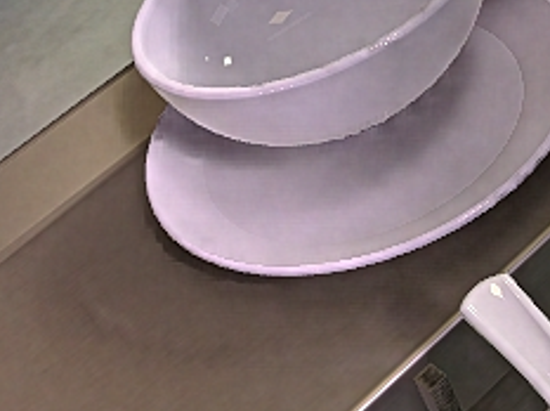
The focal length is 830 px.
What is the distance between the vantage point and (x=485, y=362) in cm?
23.0

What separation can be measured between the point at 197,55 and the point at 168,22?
0.01 meters

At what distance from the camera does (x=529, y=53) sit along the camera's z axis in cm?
25.9

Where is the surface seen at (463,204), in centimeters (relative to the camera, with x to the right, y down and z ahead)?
(5.0, 0.0, 22.2)

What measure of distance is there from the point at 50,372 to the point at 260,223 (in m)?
0.08

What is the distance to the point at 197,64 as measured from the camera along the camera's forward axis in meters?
0.29

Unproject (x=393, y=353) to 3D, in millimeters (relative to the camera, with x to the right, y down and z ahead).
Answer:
(30, 38, 215)

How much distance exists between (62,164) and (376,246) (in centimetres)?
15.0

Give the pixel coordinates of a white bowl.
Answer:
(362, 38)

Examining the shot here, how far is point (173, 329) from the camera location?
249 millimetres

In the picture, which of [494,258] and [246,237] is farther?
[246,237]

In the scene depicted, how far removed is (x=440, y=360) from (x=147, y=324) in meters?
0.09

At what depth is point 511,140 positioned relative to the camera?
23.9cm

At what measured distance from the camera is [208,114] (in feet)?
0.78

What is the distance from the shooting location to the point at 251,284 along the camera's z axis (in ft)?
0.82

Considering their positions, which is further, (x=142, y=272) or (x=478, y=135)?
(x=142, y=272)

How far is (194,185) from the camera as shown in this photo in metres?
0.28

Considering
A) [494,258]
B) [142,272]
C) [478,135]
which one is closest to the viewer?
[494,258]
